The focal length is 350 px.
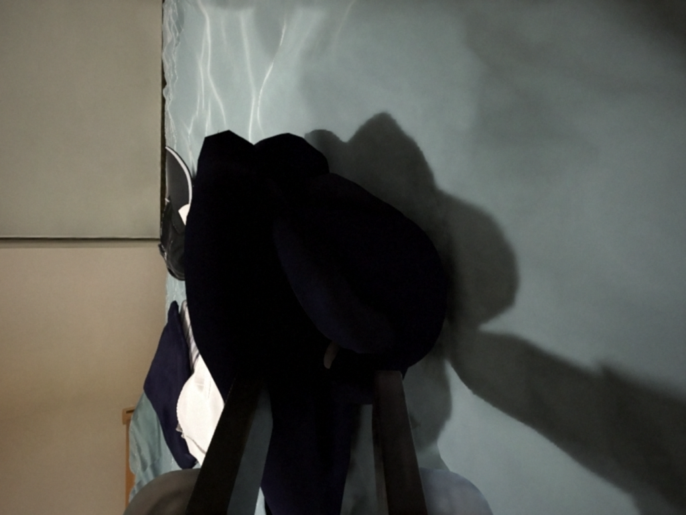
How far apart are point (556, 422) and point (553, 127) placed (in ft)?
0.247

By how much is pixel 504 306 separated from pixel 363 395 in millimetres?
57

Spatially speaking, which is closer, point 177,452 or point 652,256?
point 652,256

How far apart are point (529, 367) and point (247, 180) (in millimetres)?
94

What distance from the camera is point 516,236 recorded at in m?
0.093

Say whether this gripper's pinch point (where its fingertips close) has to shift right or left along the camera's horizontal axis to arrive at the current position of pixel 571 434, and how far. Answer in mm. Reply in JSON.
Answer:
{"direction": "right", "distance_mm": 64}

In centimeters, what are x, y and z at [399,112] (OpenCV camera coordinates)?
(1.9, -4.9, 11.9)

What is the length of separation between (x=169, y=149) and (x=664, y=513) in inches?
28.93

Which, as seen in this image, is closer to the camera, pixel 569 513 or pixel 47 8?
pixel 569 513

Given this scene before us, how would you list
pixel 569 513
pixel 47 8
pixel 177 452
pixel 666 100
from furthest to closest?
pixel 47 8, pixel 177 452, pixel 569 513, pixel 666 100

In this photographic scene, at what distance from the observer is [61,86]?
1.402 m

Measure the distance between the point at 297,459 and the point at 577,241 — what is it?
10.8cm

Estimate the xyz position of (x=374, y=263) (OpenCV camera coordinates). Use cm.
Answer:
(0.8, 0.2, 9.3)

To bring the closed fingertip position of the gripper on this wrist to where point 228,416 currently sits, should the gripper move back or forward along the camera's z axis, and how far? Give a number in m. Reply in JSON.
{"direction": "back", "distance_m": 0.020}

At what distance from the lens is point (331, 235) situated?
0.316ft

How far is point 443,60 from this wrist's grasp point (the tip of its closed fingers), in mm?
99

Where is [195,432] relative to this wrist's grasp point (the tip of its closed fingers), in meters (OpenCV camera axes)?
(-0.185, 0.188, 0.360)

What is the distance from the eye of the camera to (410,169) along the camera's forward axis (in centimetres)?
12.2

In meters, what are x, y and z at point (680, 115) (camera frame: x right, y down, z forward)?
(0.067, -0.028, 0.071)

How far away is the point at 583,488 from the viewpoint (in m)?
0.090

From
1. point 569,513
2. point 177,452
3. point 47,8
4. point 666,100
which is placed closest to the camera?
point 666,100

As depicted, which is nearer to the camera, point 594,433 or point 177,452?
point 594,433

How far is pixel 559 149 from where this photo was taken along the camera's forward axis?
8.8 cm

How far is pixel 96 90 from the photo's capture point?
4.775 feet

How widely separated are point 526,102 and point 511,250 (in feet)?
0.122

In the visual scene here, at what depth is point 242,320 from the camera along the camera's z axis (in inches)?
3.38

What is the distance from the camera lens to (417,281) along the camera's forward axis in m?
0.095
